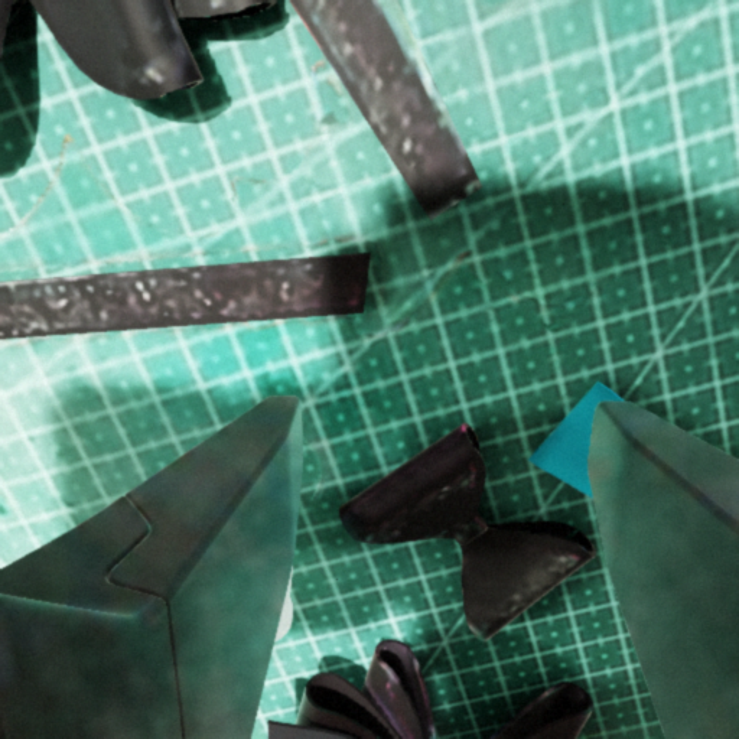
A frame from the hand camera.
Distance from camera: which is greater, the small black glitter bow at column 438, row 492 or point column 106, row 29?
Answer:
the small black glitter bow at column 438, row 492
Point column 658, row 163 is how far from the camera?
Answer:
15.8cm
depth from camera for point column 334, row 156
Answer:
15.8cm
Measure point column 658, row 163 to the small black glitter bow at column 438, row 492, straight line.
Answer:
7.6cm
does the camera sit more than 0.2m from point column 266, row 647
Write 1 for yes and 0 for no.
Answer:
0
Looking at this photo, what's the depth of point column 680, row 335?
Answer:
17.3cm
